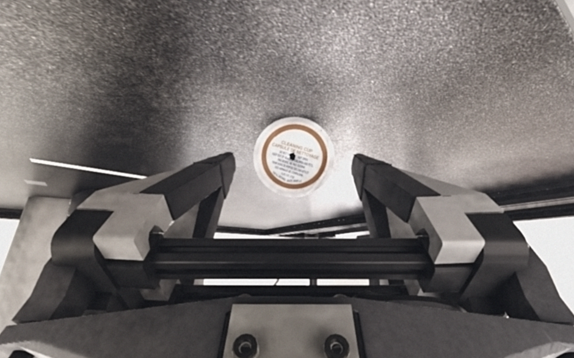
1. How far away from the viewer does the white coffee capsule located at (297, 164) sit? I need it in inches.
Approx. 6.8 inches
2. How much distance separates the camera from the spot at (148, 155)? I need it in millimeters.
Approx. 253 millimeters
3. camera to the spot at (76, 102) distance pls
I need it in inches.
Approx. 6.7 inches
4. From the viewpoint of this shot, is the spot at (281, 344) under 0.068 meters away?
Yes
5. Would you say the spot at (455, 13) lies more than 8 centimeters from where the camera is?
Yes
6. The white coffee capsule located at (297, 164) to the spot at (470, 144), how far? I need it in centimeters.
Approx. 14.4 centimeters
